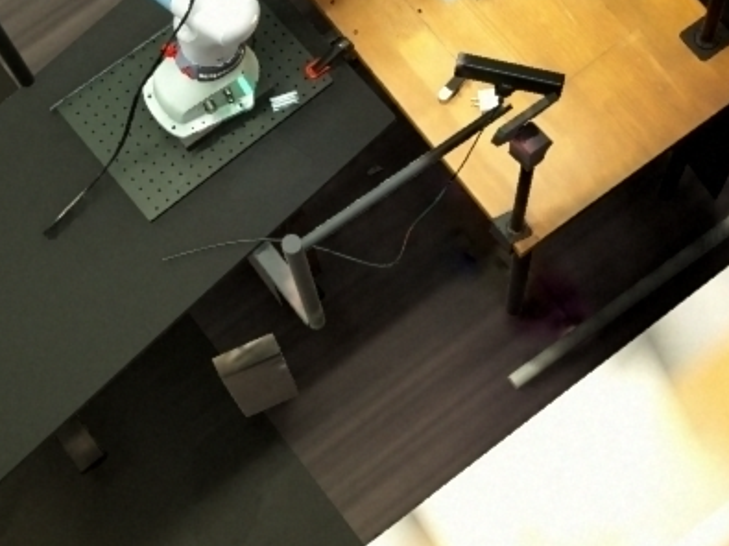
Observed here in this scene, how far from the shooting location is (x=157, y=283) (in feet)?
9.02

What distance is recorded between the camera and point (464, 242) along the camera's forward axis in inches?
139.63

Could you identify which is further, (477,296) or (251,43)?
(477,296)

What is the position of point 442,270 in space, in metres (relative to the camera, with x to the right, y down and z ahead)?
(0.186, -0.007, 3.529)

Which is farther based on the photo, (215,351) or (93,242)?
(215,351)

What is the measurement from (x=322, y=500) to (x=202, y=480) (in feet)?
0.93

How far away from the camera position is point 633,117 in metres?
2.81

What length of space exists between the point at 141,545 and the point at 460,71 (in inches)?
60.74

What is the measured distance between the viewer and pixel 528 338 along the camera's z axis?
3467mm

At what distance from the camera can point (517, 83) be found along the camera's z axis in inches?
92.26

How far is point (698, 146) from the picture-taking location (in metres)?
3.44

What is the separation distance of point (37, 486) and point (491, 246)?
1.21 meters

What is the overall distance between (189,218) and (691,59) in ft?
3.33

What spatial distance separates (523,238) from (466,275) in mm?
777

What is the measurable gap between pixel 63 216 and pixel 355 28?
26.59 inches

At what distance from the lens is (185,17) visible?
244.2 cm

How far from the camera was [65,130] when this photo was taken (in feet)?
9.36

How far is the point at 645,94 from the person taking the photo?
2826mm

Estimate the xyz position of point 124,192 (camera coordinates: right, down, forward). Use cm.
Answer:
(-45.6, -15.3, 280.8)

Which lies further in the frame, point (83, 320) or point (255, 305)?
point (255, 305)

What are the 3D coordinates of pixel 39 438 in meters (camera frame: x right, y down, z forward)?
(-0.589, 0.300, 2.675)
